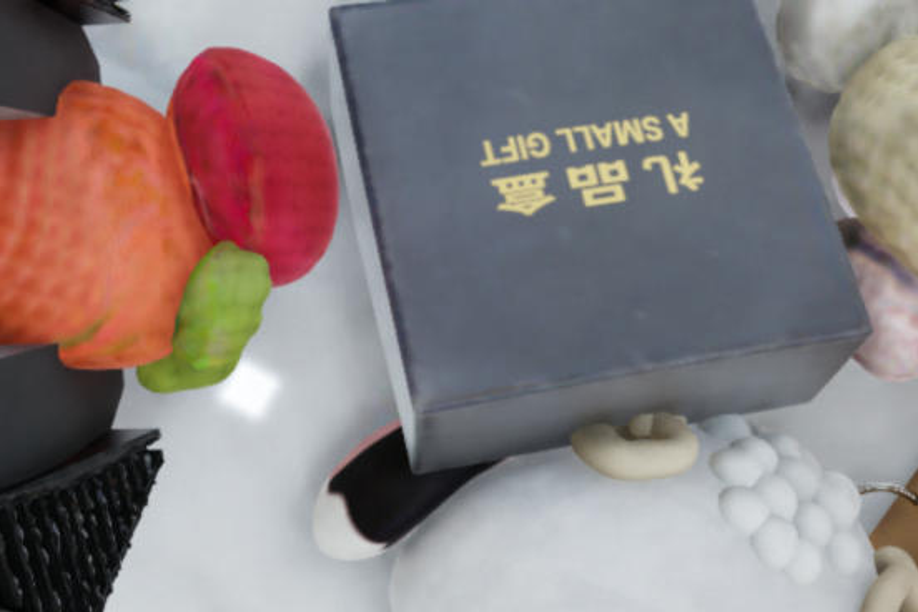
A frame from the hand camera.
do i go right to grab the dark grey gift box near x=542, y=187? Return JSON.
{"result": true}
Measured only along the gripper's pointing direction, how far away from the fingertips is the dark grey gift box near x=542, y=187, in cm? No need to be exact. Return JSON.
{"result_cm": 2}
